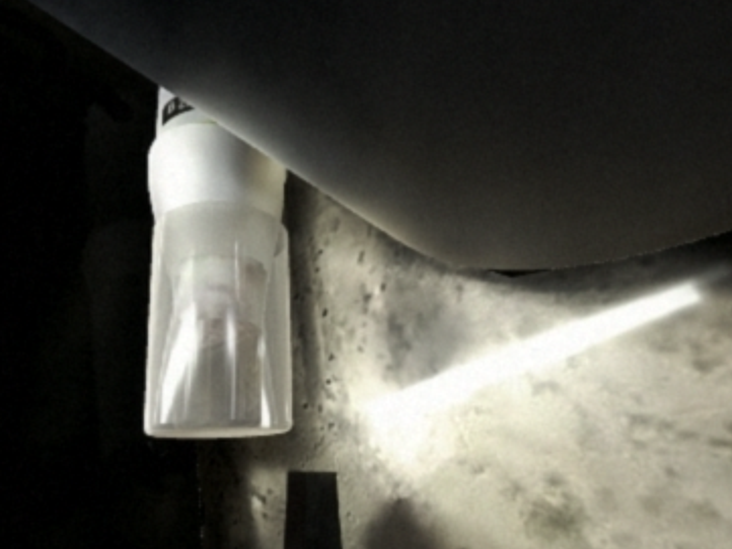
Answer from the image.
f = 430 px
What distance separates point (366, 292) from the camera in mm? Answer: 149 mm
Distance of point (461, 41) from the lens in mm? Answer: 46 mm
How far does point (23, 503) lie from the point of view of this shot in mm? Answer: 96 mm
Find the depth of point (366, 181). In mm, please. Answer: 74 mm
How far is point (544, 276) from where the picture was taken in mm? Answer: 115 mm
